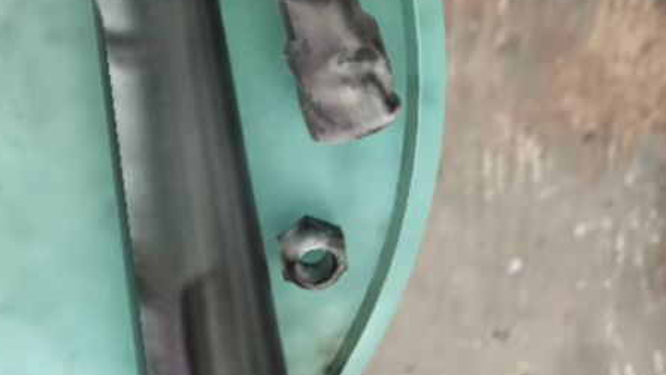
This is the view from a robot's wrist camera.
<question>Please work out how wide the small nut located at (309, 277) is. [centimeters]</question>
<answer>That'd be about 1.0cm.</answer>
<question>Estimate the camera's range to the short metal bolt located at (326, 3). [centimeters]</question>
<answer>It's 14.7cm away.</answer>
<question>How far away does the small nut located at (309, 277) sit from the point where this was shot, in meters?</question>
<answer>Depth: 0.168m.</answer>
